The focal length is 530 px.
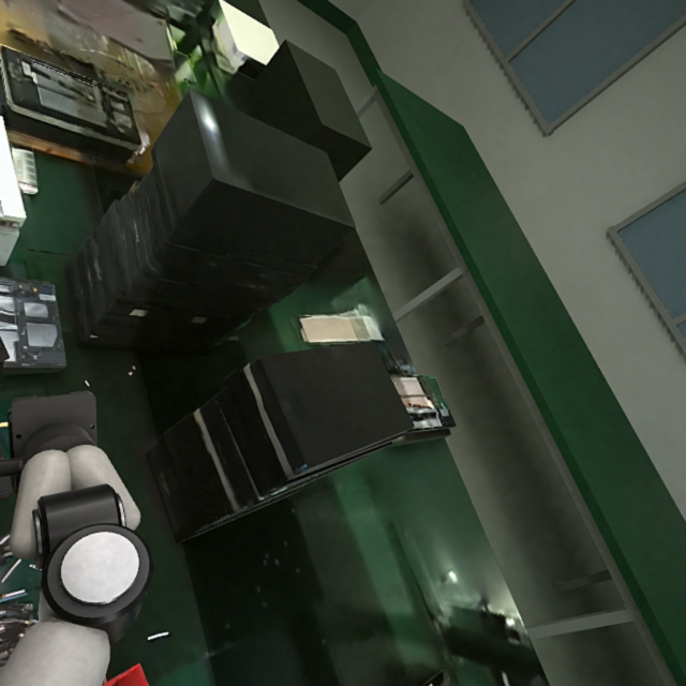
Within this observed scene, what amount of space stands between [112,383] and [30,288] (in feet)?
0.63

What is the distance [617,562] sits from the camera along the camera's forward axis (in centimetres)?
189.6

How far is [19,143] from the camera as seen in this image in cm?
99.3

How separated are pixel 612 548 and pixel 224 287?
5.856 ft

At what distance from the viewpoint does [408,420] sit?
0.82 m

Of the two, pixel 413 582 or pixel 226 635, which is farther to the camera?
pixel 413 582

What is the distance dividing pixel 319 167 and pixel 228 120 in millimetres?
164

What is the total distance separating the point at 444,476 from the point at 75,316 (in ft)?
3.14

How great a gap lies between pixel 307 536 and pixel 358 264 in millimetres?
886

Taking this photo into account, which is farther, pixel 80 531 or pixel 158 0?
pixel 158 0

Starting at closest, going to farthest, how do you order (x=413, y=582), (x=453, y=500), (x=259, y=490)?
(x=259, y=490) → (x=413, y=582) → (x=453, y=500)

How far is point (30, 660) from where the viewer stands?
0.29 metres

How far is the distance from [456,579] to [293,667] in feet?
1.64

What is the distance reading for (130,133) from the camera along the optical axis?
1113mm

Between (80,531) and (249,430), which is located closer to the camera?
(80,531)

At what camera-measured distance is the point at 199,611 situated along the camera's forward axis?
798mm

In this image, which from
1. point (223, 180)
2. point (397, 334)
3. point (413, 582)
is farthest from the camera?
point (397, 334)

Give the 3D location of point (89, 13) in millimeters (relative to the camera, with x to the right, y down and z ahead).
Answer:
(-629, -818, 1315)

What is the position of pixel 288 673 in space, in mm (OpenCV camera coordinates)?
(-86, 527, 844)

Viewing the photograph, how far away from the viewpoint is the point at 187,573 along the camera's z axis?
812mm

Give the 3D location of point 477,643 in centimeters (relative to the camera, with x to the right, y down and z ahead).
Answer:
(29.6, 66.1, 116.4)

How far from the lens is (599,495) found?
199.6 cm

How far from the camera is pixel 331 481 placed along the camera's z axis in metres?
1.11
